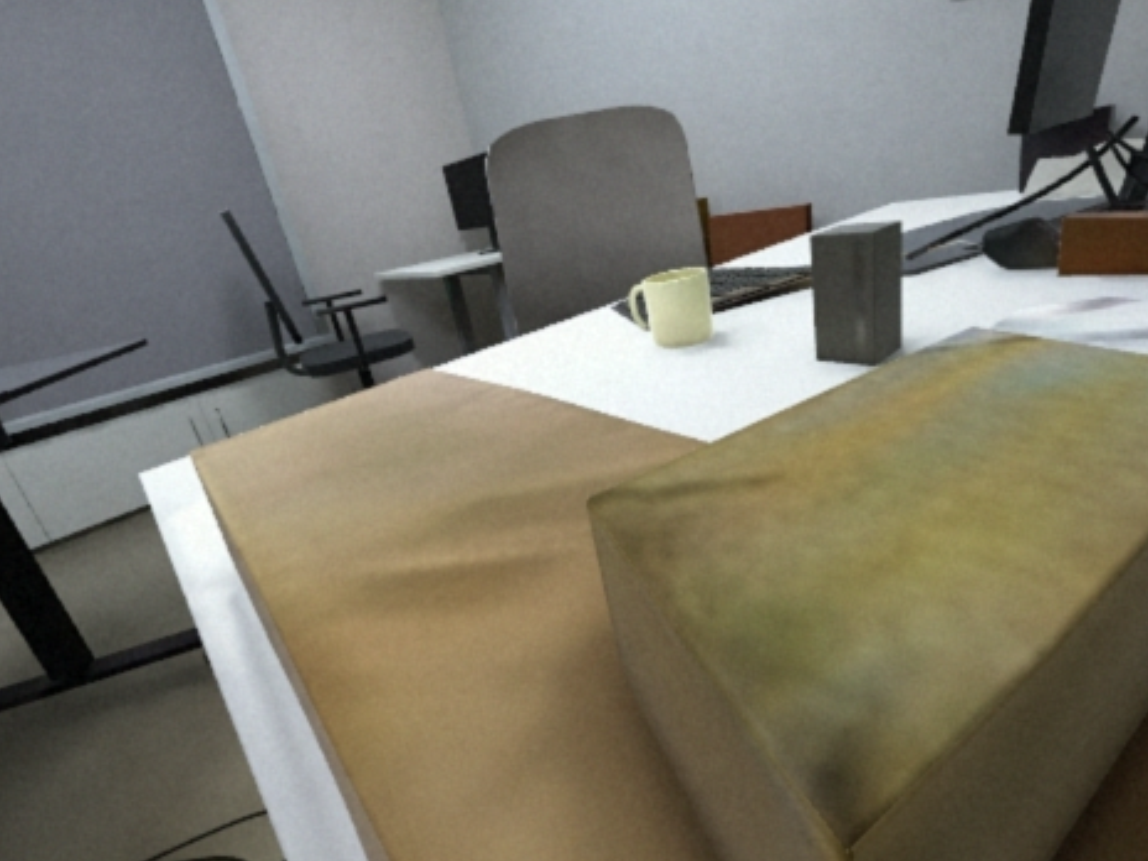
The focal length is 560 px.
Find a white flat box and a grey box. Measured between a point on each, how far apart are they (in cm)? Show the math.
White flat box: at (1099, 312), depth ≈ 50.6 cm
Grey box: at (872, 310), depth ≈ 48.8 cm
Offset across the image ≈ 21.2 cm
Depth offset = 50.6 - 48.8 = 1.8 cm
Straight-line distance = √(offset across the image² + depth offset²) = √(21.2² + 1.8²) = 21.3 cm
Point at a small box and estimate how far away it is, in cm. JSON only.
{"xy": [985, 530], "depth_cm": 9.1}
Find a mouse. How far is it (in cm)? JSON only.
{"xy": [1037, 236], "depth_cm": 69.8}
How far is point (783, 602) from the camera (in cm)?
8.3
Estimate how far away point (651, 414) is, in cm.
48.9
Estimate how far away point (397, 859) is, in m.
0.105
